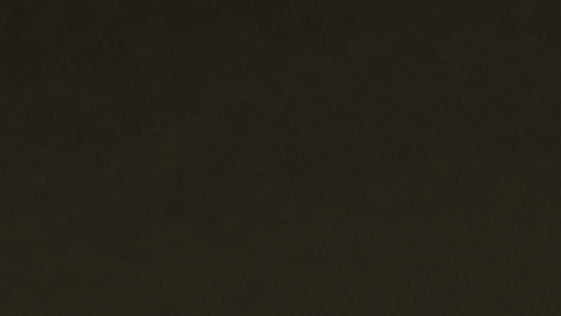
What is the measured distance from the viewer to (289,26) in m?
0.159

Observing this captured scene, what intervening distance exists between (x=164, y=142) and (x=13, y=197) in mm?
21

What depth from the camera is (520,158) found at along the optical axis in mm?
174

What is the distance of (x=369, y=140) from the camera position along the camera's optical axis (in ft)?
0.560

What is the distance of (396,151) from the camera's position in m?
0.172

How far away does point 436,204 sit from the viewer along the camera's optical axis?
17.8cm

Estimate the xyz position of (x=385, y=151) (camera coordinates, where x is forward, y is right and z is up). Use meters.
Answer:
(0.172, 0.013, 0.001)

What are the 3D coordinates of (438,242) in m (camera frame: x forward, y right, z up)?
(0.183, 0.021, -0.011)

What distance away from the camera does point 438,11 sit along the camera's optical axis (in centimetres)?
15.9

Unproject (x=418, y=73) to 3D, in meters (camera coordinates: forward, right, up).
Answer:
(0.164, 0.017, 0.010)

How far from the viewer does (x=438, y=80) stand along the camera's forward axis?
6.50 inches

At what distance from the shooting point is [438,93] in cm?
16.6

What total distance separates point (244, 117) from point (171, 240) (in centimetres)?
2.2

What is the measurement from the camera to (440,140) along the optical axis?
0.171 meters
